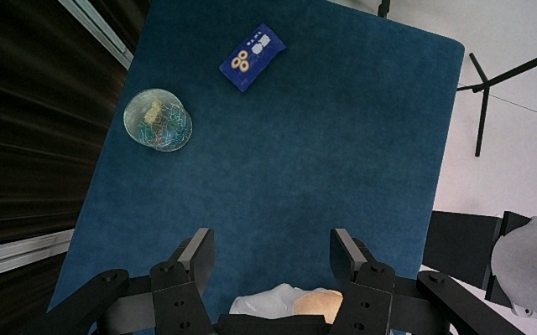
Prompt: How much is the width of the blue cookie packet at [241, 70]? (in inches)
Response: 2.4 inches

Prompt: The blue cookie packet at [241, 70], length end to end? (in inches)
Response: 4.9 inches

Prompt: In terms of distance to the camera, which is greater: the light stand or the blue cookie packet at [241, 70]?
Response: the light stand

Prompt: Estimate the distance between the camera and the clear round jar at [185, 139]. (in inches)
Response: 18.7 inches

